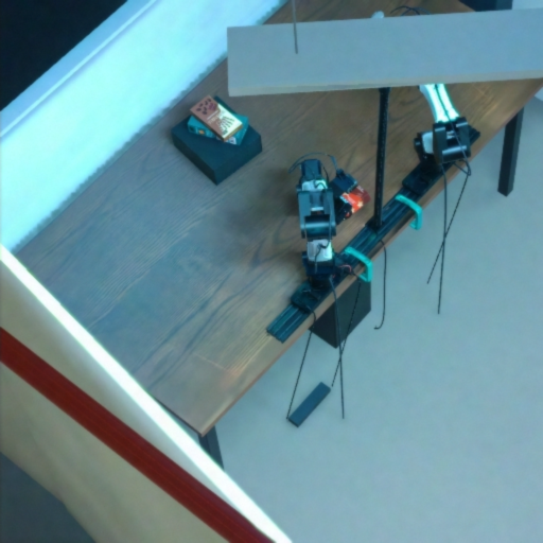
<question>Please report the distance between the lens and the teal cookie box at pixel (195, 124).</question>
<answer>4.57 m</answer>
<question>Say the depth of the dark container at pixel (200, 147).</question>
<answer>4.57 m</answer>
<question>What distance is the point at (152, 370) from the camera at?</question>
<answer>4.30 m</answer>
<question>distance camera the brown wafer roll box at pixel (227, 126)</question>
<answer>4.53 m</answer>
